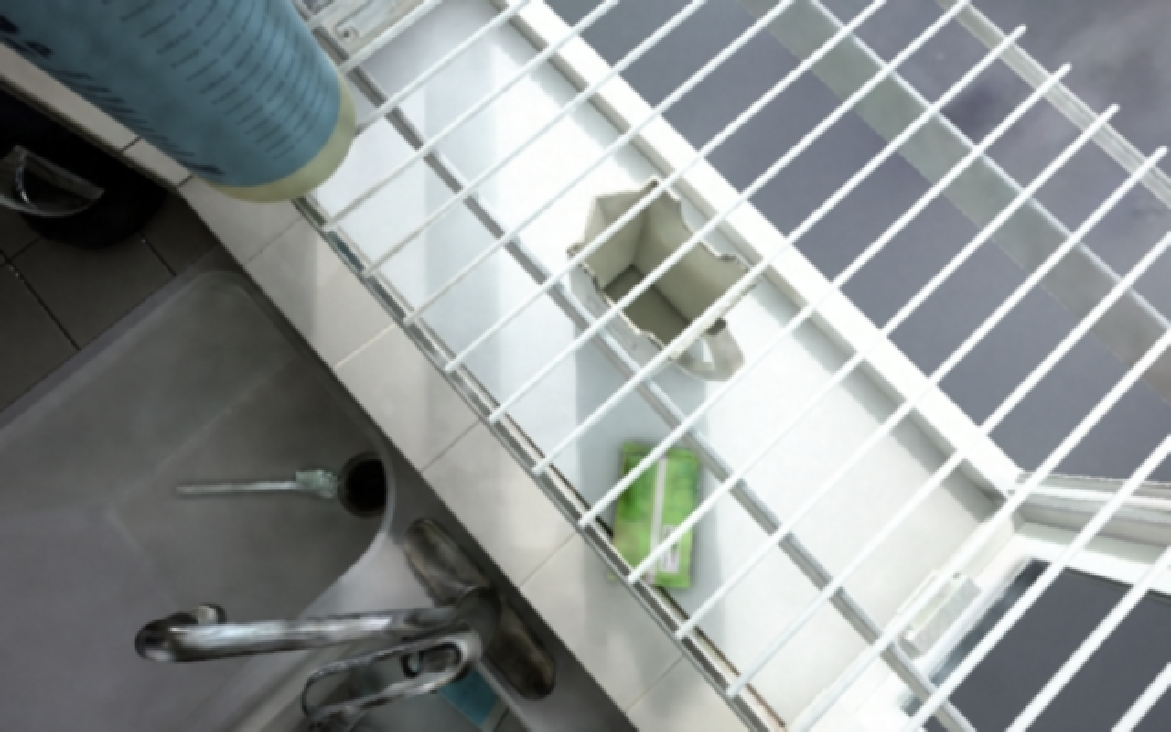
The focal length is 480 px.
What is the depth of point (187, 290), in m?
0.61
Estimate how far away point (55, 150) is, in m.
0.50
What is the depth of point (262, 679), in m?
0.55
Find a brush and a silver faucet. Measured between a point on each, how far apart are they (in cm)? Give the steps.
Brush: pixel (311, 482), depth ≈ 81.4 cm
Silver faucet: pixel (527, 661), depth ≈ 54.5 cm
Gap across the image ≈ 42.1 cm
Depth gap = 81.4 - 54.5 = 26.9 cm
Total distance = √(gap across the image² + depth gap²) = √(42.1² + 26.9²) = 50.0 cm
